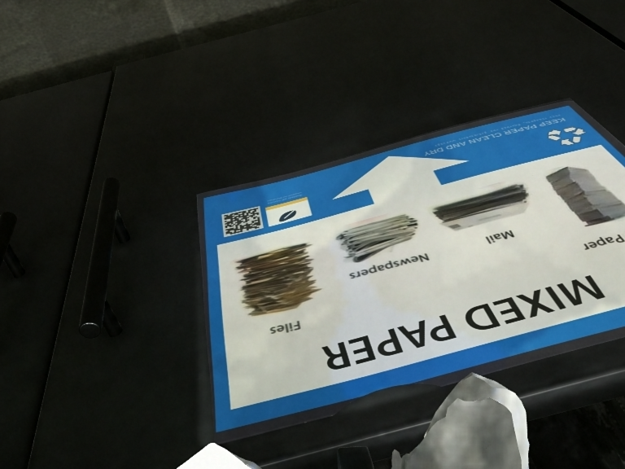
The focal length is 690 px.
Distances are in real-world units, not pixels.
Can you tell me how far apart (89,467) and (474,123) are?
35.2 cm

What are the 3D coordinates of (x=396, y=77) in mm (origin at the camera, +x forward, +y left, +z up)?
(614, -75, 140)

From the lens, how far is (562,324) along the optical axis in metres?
0.34

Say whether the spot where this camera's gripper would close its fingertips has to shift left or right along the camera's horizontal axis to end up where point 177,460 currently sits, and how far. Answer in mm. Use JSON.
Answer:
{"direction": "left", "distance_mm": 89}

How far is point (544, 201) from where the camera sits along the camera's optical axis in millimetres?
424

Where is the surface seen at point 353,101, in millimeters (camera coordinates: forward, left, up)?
(594, -35, 115)

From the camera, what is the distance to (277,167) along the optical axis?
531mm

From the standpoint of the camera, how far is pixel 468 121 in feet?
1.72

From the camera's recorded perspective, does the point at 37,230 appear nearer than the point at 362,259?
No

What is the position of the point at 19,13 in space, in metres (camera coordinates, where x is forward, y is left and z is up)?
(0.836, 0.356, 0.268)

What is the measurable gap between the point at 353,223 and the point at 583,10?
36.7cm

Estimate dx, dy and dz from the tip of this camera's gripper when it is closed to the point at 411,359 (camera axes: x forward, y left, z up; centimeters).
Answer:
(18.6, -2.5, -0.4)

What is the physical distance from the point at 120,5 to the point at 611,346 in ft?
2.38

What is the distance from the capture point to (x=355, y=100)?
0.59 metres

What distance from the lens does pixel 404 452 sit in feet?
1.07

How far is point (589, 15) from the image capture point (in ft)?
2.09

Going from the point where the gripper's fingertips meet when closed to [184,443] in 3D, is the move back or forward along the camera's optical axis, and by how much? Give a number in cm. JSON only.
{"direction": "forward", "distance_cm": 17.4}

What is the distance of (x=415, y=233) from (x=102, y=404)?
0.21 metres

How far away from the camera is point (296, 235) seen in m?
0.45

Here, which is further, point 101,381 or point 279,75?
point 279,75

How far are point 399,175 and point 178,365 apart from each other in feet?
0.67

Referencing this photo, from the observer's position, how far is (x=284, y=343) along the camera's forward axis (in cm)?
37.4

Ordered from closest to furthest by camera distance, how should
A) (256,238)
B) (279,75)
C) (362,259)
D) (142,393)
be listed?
(142,393) → (362,259) → (256,238) → (279,75)

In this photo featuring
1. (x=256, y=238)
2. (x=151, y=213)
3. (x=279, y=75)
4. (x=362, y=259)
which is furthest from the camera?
(x=279, y=75)

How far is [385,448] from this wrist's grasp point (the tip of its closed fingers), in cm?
16.6

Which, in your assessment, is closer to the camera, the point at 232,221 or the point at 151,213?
the point at 232,221

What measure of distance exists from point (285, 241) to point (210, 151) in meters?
0.16
